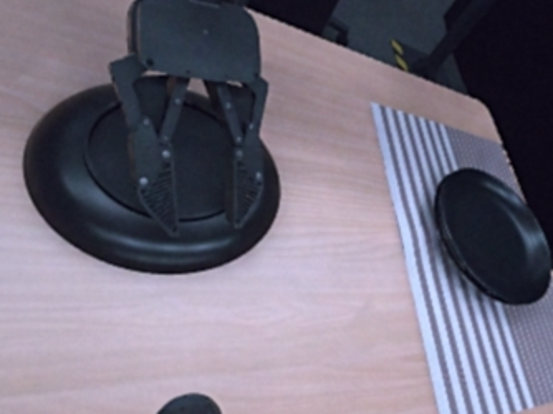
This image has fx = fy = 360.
The camera is separated from the black plate @ (494, 212) by 19.1 inches.
The direct distance between the black plate @ (494, 212) and the surface at (494, 20) works out to 58.1 inches.
The range from the camera to the surface at (480, 78) is 59.9 inches.
In camera coordinates, the surface at (494, 20) has a depth of 58.9 inches.
Along the viewing axis, the surface at (469, 116) lies beyond the surface at (399, 154) by 5.1 inches.
The distance from the camera to the surface at (278, 156) is 17.2 inches.
The surface at (288, 393) lies at roughly 12.2 inches from the camera.
